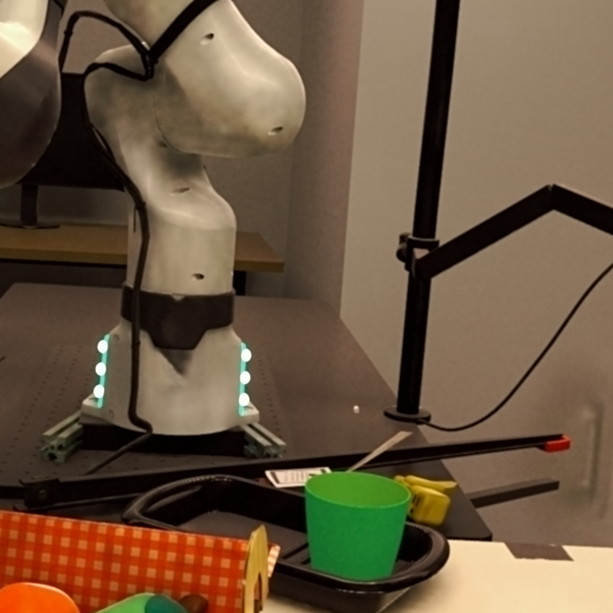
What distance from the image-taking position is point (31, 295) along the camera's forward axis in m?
1.994

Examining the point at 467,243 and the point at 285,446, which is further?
the point at 467,243

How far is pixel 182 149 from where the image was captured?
1108mm

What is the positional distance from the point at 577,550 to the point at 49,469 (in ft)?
1.617

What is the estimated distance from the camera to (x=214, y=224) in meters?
1.102

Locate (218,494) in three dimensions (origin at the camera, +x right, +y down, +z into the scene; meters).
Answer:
(-0.077, 0.165, 0.977)

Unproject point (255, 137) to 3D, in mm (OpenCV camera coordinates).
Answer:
(-48, -159, 1040)

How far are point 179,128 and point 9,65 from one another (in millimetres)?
472

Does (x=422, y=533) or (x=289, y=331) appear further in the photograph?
(x=289, y=331)

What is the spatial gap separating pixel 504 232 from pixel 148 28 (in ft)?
1.482

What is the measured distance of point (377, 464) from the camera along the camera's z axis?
3.806ft

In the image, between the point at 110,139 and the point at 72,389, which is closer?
the point at 110,139

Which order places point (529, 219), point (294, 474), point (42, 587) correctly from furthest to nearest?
point (529, 219) > point (294, 474) > point (42, 587)

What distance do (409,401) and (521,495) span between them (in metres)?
0.183

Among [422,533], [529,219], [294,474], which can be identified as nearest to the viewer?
[422,533]

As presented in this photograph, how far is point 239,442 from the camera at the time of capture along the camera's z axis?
1149 millimetres

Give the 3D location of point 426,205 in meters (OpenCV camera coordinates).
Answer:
(0.144, -0.122, 1.337)

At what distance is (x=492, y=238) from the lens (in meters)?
1.225

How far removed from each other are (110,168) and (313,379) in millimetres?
579

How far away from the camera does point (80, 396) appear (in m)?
1.327

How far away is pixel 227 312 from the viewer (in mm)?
1136

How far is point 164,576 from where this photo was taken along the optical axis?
654mm

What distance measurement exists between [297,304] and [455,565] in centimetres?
123.9
